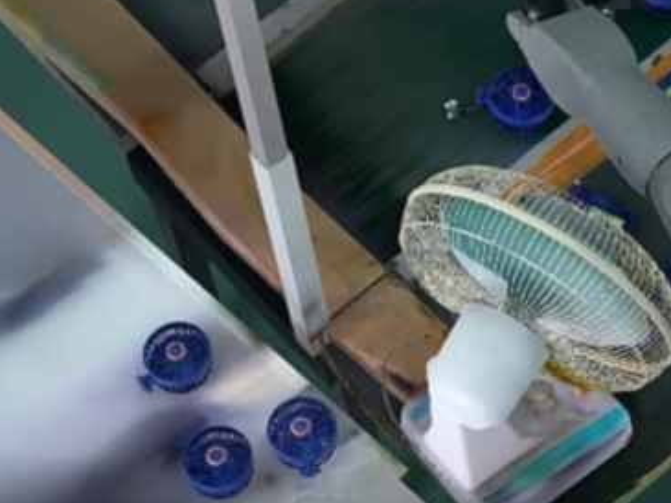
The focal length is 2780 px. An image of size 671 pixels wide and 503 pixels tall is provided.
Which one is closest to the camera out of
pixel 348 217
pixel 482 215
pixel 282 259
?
pixel 482 215

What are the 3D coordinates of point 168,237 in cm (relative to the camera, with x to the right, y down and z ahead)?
(-24.0, -2.0, 398.9)

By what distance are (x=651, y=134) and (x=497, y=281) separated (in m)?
0.256

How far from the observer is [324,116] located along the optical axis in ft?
12.237

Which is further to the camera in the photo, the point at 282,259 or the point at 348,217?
the point at 348,217

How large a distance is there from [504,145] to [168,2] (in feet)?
1.720

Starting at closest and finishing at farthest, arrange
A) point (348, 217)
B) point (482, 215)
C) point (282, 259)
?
1. point (482, 215)
2. point (282, 259)
3. point (348, 217)

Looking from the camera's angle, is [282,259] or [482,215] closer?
[482,215]

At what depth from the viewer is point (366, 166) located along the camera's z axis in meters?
3.688

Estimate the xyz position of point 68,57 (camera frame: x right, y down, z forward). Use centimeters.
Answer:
(-36.0, -26.2, 375.8)

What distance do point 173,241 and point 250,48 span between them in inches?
41.63

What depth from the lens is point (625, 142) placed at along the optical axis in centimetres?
329.1

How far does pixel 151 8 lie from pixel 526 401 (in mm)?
819

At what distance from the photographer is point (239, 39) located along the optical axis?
9.571ft

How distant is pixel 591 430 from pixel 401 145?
0.505 meters

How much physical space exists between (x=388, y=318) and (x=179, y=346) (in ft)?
0.880

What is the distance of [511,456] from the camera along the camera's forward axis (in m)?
3.404

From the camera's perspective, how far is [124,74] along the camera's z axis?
147.12 inches

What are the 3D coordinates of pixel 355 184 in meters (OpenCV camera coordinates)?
(0.027, -0.089, 3.676)

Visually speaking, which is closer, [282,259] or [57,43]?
[282,259]

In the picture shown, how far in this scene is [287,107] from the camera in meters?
3.742

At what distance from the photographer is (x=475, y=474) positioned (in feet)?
11.096

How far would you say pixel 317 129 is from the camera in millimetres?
3721
